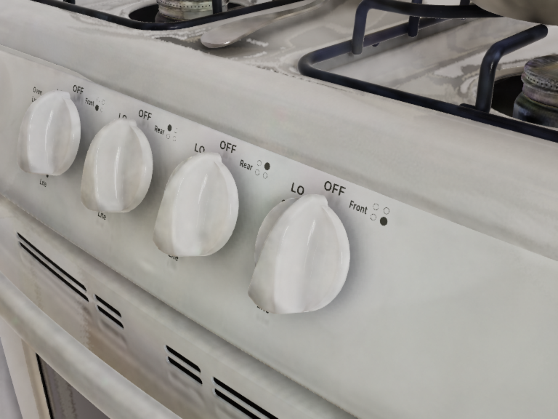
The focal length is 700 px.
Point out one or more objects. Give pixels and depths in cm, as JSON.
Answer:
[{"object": "spoon", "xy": [210, 38], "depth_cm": 39.4}, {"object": "knob", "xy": [123, 149], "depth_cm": 38.5}]

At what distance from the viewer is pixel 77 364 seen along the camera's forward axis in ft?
1.288

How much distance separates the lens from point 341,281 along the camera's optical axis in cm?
29.5

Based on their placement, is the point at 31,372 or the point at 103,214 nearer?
the point at 103,214

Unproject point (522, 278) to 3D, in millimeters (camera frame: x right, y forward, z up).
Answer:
(90, 256, -25)

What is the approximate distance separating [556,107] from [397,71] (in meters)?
0.099

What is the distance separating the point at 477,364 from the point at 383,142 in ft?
0.318

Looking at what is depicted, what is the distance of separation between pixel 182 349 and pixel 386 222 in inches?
6.60

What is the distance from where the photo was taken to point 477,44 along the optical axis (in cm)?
47.8

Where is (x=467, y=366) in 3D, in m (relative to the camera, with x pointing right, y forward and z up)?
(0.074, 0.273, -0.062)

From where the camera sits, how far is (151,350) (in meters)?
0.435

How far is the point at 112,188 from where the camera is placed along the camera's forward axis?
38.5cm

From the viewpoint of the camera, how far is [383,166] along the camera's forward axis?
11.57 inches

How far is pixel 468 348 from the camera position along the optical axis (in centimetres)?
27.2

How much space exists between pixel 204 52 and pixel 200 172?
0.087 metres

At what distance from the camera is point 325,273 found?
0.296 m

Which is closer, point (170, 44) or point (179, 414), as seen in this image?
point (170, 44)

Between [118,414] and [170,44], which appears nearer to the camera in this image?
[118,414]
